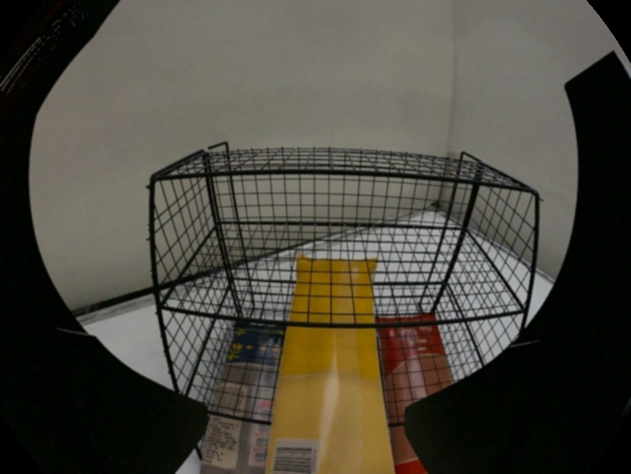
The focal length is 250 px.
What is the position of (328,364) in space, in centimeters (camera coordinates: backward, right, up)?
(-14.4, 0.8, -8.2)

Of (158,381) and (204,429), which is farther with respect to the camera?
(158,381)

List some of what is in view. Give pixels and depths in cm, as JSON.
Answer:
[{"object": "black wire basket", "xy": [186, 160], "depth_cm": 16.7}]

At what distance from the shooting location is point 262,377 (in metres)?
0.220

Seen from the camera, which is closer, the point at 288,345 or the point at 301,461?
the point at 301,461

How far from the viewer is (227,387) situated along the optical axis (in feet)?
0.685

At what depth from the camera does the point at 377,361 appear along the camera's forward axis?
0.160m

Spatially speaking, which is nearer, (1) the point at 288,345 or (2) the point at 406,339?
(1) the point at 288,345

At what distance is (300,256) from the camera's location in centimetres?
27.2

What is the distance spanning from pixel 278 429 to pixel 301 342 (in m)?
0.066

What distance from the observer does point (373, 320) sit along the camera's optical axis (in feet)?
0.627

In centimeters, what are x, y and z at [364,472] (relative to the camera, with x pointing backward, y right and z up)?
(-8.7, 2.6, -12.4)

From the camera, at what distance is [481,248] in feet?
0.623

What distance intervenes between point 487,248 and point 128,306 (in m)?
0.733

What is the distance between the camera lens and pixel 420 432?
63 millimetres

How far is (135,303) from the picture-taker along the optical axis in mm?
350

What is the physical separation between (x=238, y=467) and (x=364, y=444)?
0.127 meters

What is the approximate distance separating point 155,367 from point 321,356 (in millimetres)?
243
